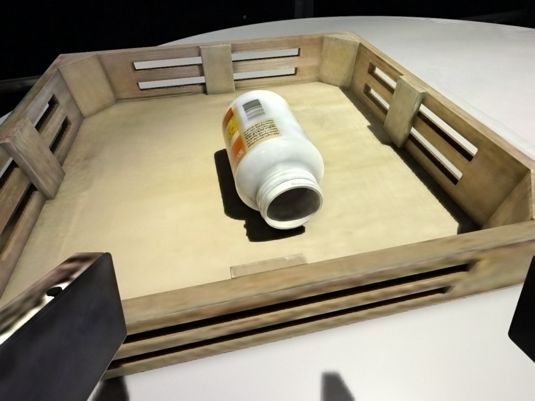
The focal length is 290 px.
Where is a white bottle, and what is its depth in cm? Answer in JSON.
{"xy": [274, 151], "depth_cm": 15.5}
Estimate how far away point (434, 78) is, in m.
0.347
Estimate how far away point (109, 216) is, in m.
0.194
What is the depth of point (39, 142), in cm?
19.9
